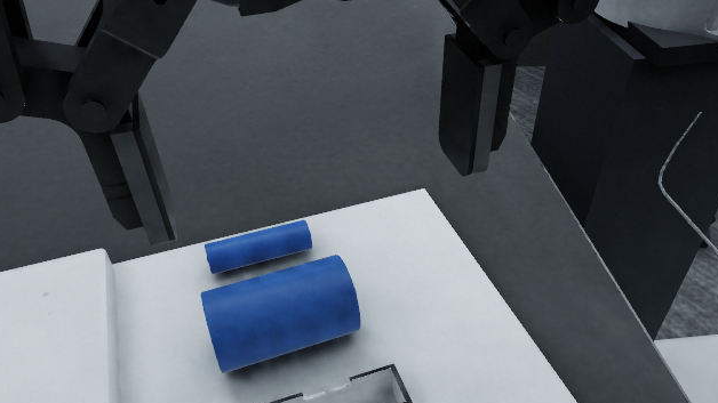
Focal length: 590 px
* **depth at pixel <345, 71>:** 45.2 centimeters
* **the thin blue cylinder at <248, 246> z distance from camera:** 27.4 centimeters
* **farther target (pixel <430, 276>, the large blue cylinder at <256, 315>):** Pixel <430, 276>
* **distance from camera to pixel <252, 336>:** 22.0 centimeters
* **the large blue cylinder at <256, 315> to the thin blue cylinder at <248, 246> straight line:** 6.0 centimeters
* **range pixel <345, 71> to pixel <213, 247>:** 22.4 centimeters
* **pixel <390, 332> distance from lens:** 24.9 centimeters
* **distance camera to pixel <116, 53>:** 12.2 centimeters
